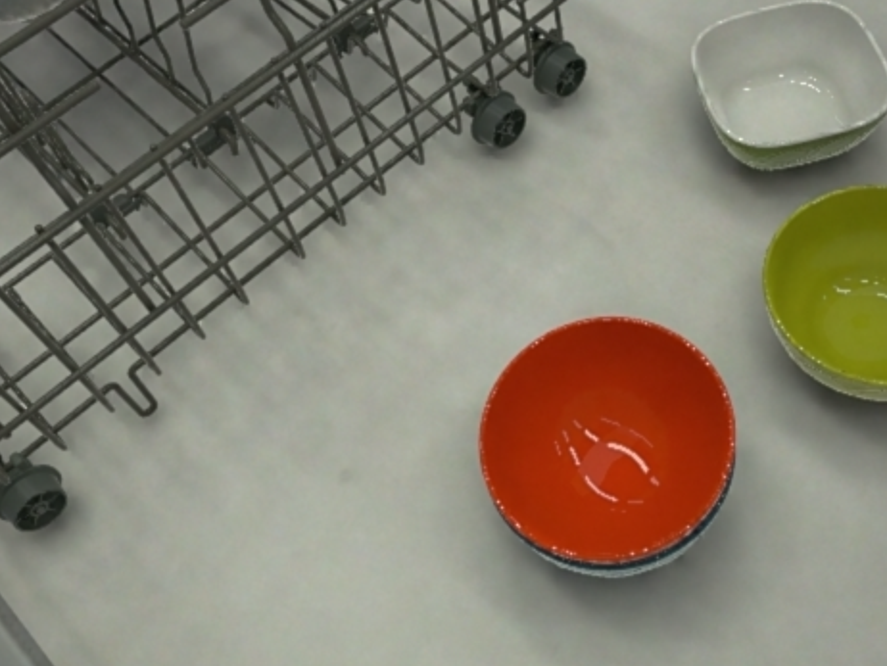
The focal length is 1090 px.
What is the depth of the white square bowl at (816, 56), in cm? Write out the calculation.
Real size ≈ 10.3 cm
Opposite edges: (705, 107), (884, 58)
Size in the image = √((884 - 705)² + (107 - 58)²) = 186 px
Depth = focal length × real size / size in the image = 1090 × 10.3 / 186 = 60.4 cm
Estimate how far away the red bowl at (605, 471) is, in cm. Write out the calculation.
Real size ≈ 11.3 cm
Opposite edges: (518, 529), (698, 349)
Size in the image = √((698 - 518)² + (529 - 349)²) = 255 px
Depth = focal length × real size / size in the image = 1090 × 11.3 / 255 = 48.3 cm
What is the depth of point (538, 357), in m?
0.512
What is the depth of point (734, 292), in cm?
58.6
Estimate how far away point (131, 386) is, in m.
0.608
